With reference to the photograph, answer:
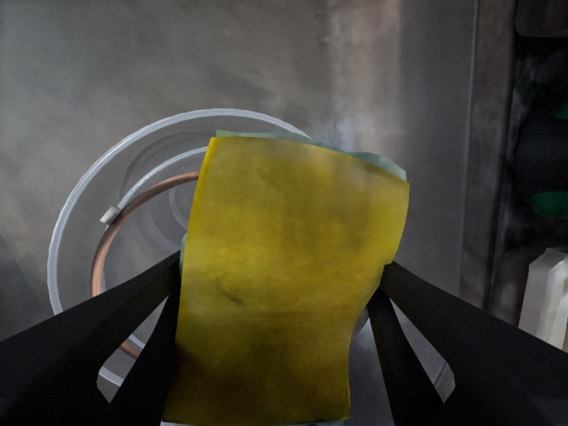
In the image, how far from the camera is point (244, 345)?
95 millimetres

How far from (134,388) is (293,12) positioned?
25.0 cm

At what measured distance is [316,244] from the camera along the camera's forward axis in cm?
8.1

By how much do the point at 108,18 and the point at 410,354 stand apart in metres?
0.23

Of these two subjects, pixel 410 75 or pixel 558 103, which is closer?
pixel 558 103

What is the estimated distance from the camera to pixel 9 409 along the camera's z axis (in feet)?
0.13

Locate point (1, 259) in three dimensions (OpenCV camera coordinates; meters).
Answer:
(-0.175, 0.029, 0.164)

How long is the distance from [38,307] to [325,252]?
0.21 meters

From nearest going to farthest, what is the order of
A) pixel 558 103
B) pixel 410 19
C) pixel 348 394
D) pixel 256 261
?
pixel 256 261
pixel 348 394
pixel 558 103
pixel 410 19

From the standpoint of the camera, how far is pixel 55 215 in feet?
0.56

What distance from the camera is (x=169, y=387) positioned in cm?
9.3

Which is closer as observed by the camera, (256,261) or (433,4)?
(256,261)

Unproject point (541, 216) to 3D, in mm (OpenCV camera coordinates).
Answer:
(194, 3, 201)

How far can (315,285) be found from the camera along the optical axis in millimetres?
84

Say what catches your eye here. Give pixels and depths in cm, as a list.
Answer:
- brown turntable roller ring [112,217]: 17.0 cm

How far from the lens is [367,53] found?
0.688 ft

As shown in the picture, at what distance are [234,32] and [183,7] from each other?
3.5cm

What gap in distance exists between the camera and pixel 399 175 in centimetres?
10.1
